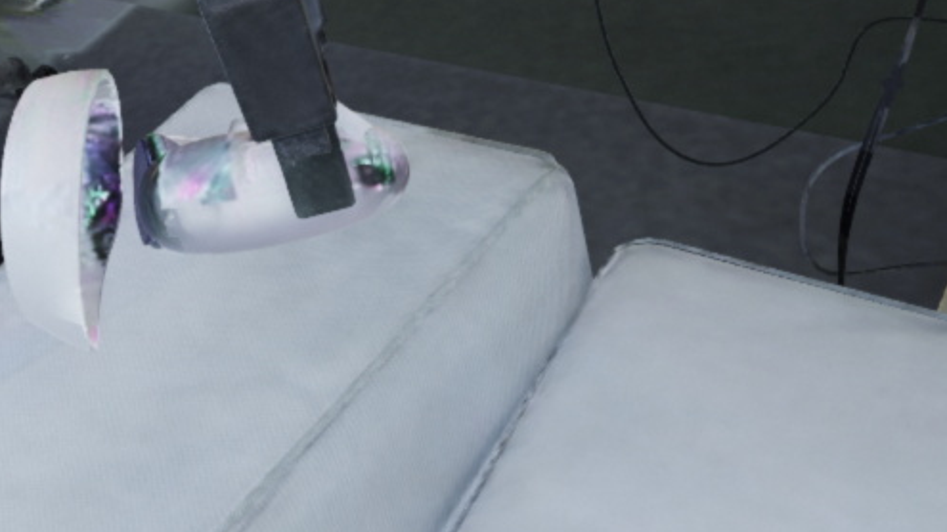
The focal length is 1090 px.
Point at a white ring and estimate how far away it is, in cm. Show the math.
Pixel: (64, 274)
Opposite edges: (61, 75), (61, 338)
Span in the image = 338 − 75 = 263 px
True span ≈ 8.8 cm
Distance = focal length × true span ÷ span in the image = 1090 × 8.8 ÷ 263 = 36.5 cm
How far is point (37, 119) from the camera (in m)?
0.35
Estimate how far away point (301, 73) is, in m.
0.32
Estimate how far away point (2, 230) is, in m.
0.35
